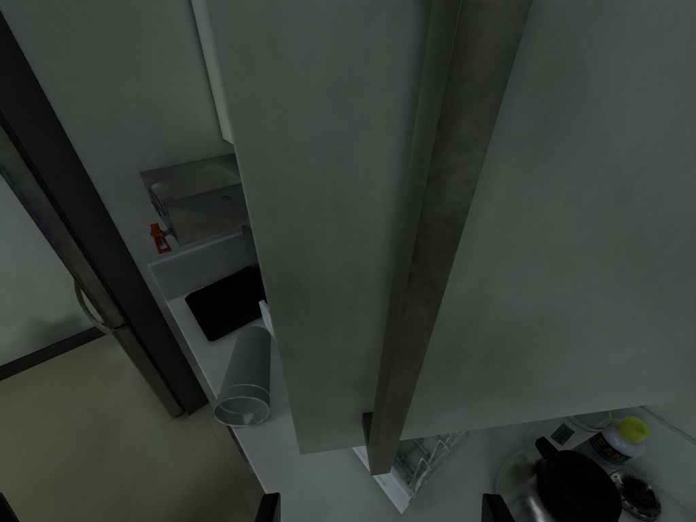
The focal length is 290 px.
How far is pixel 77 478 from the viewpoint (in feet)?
4.197

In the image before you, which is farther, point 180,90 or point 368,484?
point 180,90

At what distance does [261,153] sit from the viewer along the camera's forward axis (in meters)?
0.084

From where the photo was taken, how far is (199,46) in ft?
2.388

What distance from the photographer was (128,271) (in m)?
0.962

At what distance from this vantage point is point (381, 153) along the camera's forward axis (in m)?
0.088

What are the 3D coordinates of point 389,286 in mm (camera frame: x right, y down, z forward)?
(18, 11, 123)

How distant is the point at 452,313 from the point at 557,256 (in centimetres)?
5.1

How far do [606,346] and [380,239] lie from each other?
17.6 centimetres

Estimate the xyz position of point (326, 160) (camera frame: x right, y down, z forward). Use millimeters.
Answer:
(-6, -30, 87)

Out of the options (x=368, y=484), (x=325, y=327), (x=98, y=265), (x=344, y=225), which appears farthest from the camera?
(x=98, y=265)

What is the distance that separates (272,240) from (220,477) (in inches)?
63.99

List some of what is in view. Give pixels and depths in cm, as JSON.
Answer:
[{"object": "container", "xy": [254, 369], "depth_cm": 68.3}, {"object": "white wire dish rack", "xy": [397, 484], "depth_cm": 48.4}, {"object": "sink stopper", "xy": [639, 489], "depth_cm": 57.1}]

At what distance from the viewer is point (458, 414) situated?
0.214 meters

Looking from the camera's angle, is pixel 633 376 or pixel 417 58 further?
pixel 633 376

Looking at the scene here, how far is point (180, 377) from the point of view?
132.7 cm

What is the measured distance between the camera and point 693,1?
0.075 metres

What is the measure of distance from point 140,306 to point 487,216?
124.1 cm
